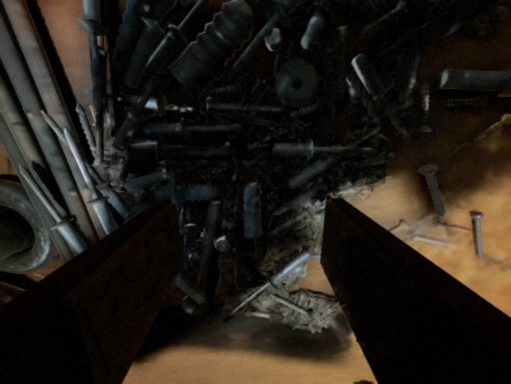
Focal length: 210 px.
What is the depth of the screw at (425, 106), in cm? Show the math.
Real size ≈ 1.9 cm
Opposite edges: (423, 131), (428, 86)
Apparent size = √((428 − 423)² + (131 − 86)²) = 45 px
Distance = focal length × real size / apparent size = 210 × 1.9 / 45 = 8.9 cm
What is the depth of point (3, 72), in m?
0.083
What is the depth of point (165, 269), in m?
0.056
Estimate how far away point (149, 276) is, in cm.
4.8
